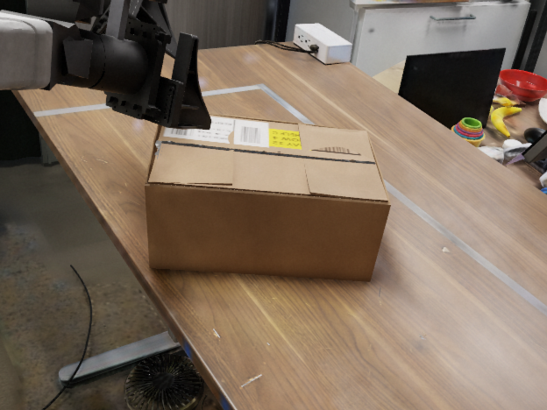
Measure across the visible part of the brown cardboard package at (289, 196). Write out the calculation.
Actual size ~ 31.4 cm
Edge pixels: (144, 188), (390, 203)
Apparent size = sqrt((390 - 144)**2 + (203 - 188)**2) = 246 px
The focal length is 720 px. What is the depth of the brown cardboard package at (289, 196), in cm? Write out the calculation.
Depth = focal length * actual size / apparent size = 720 * 31.4 / 246 = 91.9 cm
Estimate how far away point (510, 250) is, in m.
1.14
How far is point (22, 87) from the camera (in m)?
0.58
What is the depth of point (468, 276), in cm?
106.6
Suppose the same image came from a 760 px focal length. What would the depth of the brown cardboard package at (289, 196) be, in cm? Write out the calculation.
Depth = focal length * actual size / apparent size = 760 * 31.4 / 246 = 97.0 cm
